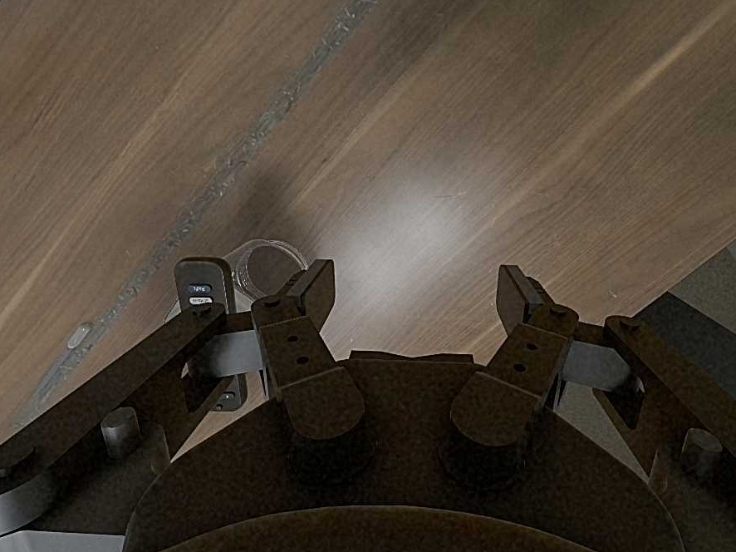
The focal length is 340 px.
point 682,92 alignment move from the gripper axis = right by 10.9 inches, then up by 4.1 inches
axial distance tip to point 160,176 = 9.8 inches
point 713,191 lateral offset from jaws = right by 13.1 inches
point 160,176 L-R distance from jaws = left by 11.7 inches
TCP to point 682,92 along tool axis = 10.0 inches
fingertip plane to point 713,191 = 10.0 inches
